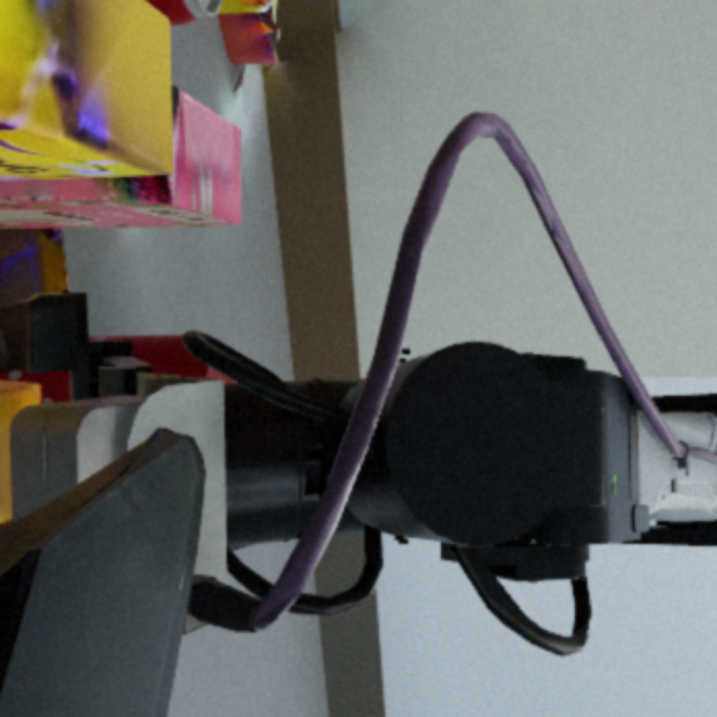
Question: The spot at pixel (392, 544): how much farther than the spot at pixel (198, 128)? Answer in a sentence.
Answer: The offset in depth of the spot at pixel (392, 544) relative to the spot at pixel (198, 128) is 3.5 feet.

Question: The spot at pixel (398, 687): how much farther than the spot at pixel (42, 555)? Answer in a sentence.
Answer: The offset in depth of the spot at pixel (398, 687) relative to the spot at pixel (42, 555) is 4.7 feet.

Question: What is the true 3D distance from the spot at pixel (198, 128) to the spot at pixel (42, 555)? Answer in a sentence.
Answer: The actual distance between the spot at pixel (198, 128) and the spot at pixel (42, 555) is close to 1.0 feet.

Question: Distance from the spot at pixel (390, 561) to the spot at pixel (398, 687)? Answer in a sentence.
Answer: The spot at pixel (390, 561) lies at a distance from the spot at pixel (398, 687) of about 0.8 feet.

